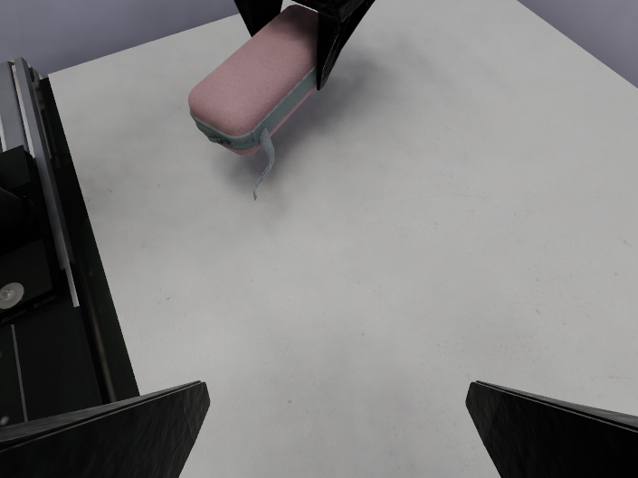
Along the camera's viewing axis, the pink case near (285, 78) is 28 centimetres out.
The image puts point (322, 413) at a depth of 25 centimetres.
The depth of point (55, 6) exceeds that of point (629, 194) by 10 centimetres.
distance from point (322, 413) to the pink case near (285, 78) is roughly 30 centimetres
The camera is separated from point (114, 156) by 37 centimetres.
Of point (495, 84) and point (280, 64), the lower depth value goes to point (280, 64).
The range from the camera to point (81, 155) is 37 centimetres.
